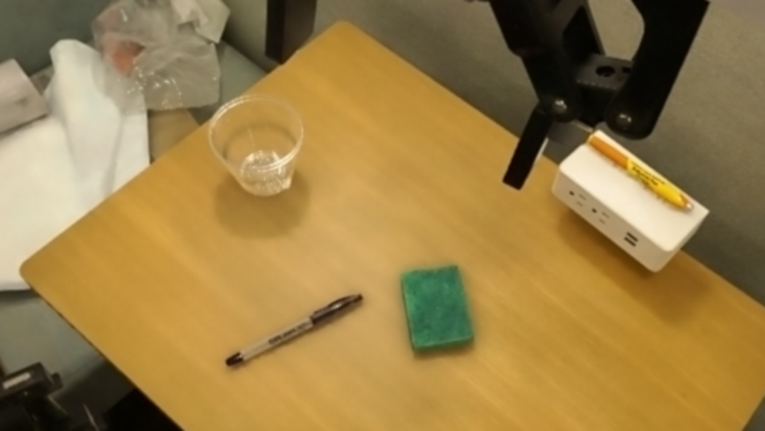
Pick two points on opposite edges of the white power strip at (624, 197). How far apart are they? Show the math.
True size ≈ 14.4 cm
Edge pixels: (569, 155), (684, 244)
Size in pixels = √((684 − 569)² + (244 − 155)²) = 145 px
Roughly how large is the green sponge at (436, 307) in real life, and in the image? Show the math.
True size ≈ 8.4 cm
Edge pixels: (430, 268), (443, 347)
Size in pixels = √((443 − 430)² + (347 − 268)²) = 80 px
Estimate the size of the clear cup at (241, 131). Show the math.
True size ≈ 9.6 cm
Edge pixels: (207, 131), (304, 131)
Size in pixels = 304 − 207 = 97 px
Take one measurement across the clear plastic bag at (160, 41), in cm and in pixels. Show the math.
True size ≈ 19.1 cm
Edge pixels: (96, 48), (220, 35)
Size in pixels = √((220 − 96)² + (48 − 35)²) = 125 px
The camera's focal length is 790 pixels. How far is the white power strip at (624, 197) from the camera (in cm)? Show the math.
Depth = focal length × true size / size in pixels = 790 × 14.4 / 145 = 78.5 cm
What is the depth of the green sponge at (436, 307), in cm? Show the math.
Depth = focal length × true size / size in pixels = 790 × 8.4 / 80 = 83.0 cm
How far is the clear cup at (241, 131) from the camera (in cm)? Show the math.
Depth = focal length × true size / size in pixels = 790 × 9.6 / 97 = 78.2 cm
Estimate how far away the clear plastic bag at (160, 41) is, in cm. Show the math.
Depth = focal length × true size / size in pixels = 790 × 19.1 / 125 = 120.7 cm
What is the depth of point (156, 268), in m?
0.798
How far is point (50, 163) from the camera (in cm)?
114.5
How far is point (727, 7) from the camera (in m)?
0.095
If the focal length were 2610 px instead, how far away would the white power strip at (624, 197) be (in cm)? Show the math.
Depth = focal length × true size / size in pixels = 2610 × 14.4 / 145 = 259.2 cm
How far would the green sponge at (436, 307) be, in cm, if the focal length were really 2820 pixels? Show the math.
Depth = focal length × true size / size in pixels = 2820 × 8.4 / 80 = 296.1 cm
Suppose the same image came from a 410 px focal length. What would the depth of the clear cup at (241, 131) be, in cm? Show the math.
Depth = focal length × true size / size in pixels = 410 × 9.6 / 97 = 40.6 cm
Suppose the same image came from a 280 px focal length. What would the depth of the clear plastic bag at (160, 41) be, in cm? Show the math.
Depth = focal length × true size / size in pixels = 280 × 19.1 / 125 = 42.8 cm
